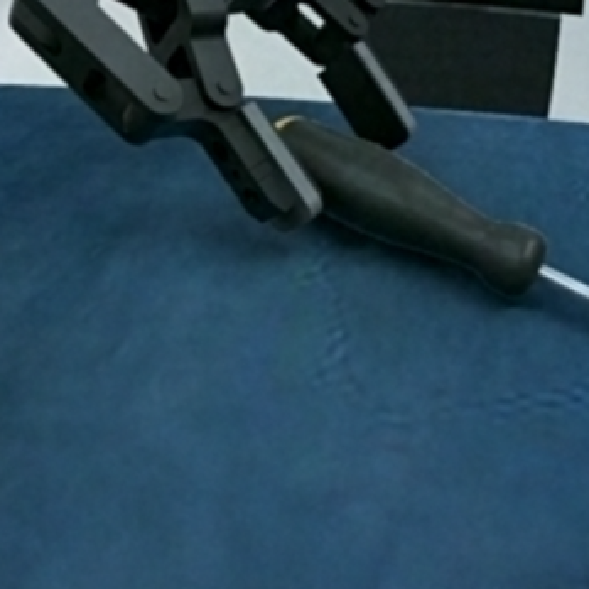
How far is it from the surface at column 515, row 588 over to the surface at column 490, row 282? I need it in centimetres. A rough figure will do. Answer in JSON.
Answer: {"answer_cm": 8}
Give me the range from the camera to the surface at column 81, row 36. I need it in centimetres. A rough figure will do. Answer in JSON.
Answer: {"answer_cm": 14}
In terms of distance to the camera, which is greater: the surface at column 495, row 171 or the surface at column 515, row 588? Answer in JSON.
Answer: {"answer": "surface at column 495, row 171"}
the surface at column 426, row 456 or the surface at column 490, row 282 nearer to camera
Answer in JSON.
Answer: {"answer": "surface at column 426, row 456"}
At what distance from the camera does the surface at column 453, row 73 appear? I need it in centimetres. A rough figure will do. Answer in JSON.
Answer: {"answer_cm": 38}
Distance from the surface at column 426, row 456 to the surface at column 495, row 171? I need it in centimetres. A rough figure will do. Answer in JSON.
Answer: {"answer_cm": 12}
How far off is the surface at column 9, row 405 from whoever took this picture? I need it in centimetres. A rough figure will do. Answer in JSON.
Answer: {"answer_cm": 15}
